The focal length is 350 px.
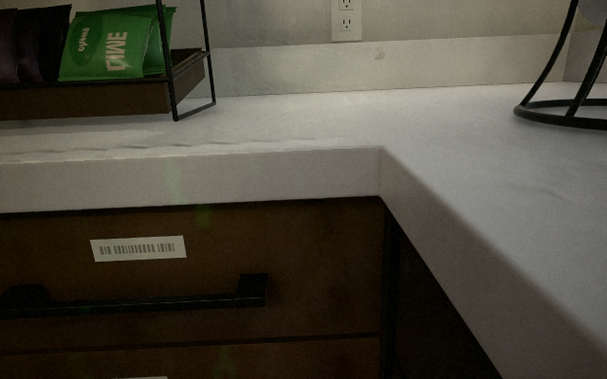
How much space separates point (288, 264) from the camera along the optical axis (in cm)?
30.2

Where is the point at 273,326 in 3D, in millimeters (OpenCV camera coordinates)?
(-27, 124, 322)

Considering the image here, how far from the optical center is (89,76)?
413mm

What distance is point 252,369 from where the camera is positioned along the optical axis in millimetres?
337

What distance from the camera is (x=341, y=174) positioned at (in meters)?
0.252

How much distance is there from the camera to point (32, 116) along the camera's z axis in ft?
1.336

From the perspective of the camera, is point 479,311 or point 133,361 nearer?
point 479,311

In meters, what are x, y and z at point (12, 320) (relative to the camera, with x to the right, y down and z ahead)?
(-0.258, 0.116, 0.314)

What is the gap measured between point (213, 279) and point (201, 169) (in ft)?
0.354

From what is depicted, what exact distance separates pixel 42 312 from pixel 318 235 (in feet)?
0.721

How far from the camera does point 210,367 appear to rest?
33.6 centimetres

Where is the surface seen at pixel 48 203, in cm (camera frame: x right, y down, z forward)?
(-18.2, 1.0, 25.4)

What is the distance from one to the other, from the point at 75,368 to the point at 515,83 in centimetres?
96.0

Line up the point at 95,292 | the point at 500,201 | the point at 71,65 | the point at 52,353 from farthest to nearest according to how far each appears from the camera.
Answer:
the point at 71,65
the point at 52,353
the point at 95,292
the point at 500,201

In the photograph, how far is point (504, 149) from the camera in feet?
0.719

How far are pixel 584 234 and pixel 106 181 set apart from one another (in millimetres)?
266

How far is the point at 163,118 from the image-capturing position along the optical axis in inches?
17.82

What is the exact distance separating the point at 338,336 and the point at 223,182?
18.7 cm

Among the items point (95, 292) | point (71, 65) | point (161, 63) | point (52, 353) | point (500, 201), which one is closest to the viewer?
point (500, 201)

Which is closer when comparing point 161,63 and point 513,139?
point 513,139

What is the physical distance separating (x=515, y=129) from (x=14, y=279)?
43.2cm

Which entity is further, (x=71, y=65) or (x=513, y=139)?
(x=71, y=65)

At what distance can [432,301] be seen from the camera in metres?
0.209
